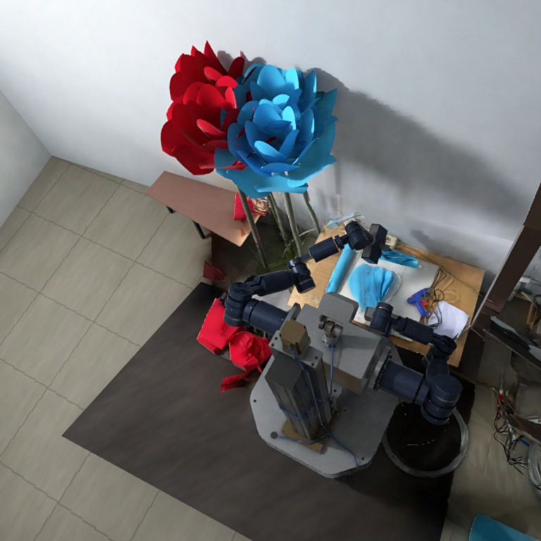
(1) What distance separates the blue glue gun at (418, 300) from the camera, in meters? Roughly is fine.
Solution: approx. 2.4 m
(2) What's the camera's distance to the spot at (525, 369), in meters? Roughly is fine.
Solution: approx. 2.4 m
(3) How far off is the spot at (360, 456) from whoever took this picture, in meters? Roughly is fine.
Solution: approx. 2.0 m
(4) Out of the spot at (285, 175) and the white paper sheet at (451, 319), which is closer in?
Solution: the spot at (285, 175)
(5) At what distance from the camera does the spot at (392, 382) appear, in meters? Roughly is fine.
Solution: approx. 1.8 m
